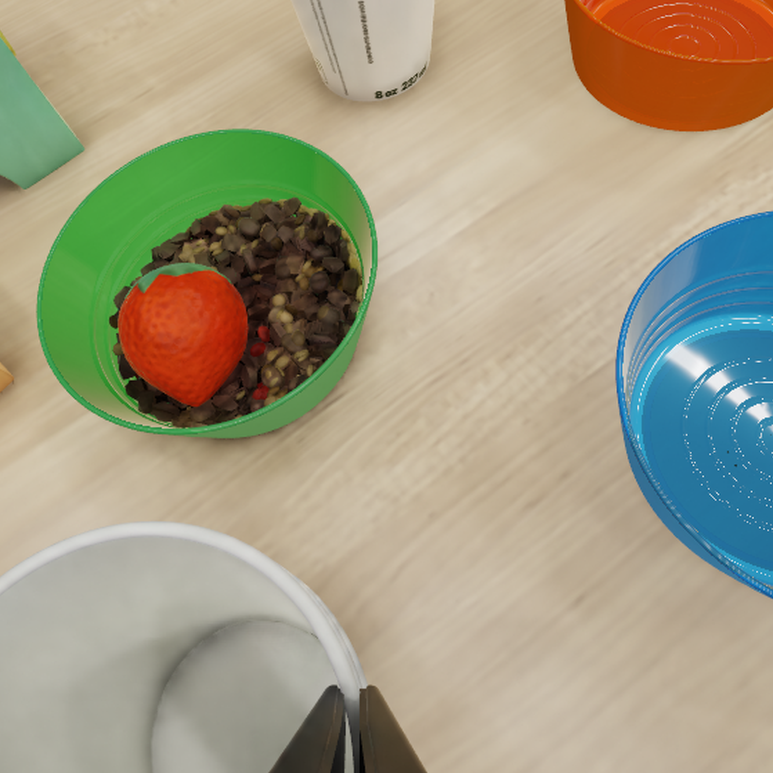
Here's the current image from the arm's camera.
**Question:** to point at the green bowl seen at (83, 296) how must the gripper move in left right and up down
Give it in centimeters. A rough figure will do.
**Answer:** 10 left / 1 up

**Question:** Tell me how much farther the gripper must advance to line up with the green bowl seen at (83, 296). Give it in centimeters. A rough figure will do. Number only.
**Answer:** 15

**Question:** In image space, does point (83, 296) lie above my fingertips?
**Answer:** yes

